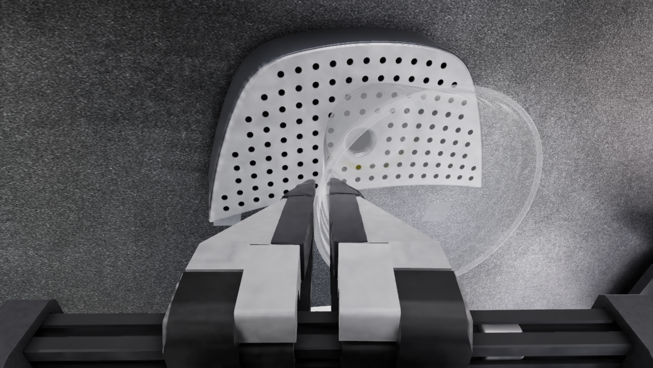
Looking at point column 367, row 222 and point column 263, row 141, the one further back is point column 263, row 141.
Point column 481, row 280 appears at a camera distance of 39.1 centimetres.
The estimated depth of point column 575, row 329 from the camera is 8.9 centimetres.
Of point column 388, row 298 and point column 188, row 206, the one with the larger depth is point column 188, row 206.
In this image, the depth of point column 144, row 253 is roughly 27.6 centimetres.
